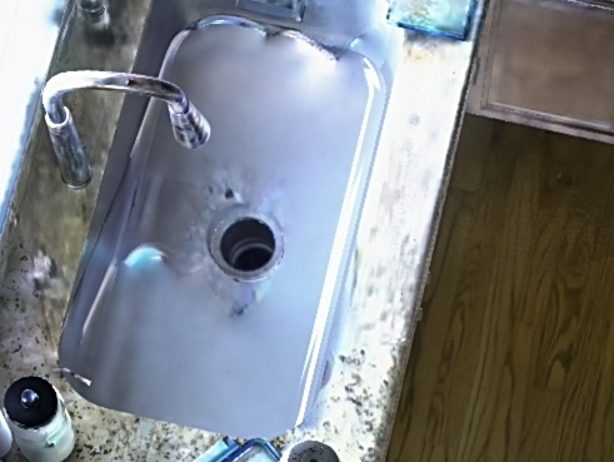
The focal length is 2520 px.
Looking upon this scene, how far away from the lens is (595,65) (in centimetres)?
435.0

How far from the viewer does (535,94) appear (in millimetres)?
4531

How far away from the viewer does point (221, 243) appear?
4.004 meters

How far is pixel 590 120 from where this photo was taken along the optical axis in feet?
15.043

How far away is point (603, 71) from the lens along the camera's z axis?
14.330 feet

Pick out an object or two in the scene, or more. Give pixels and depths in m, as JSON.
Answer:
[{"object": "white bottle", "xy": [58, 438], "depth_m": 3.552}]
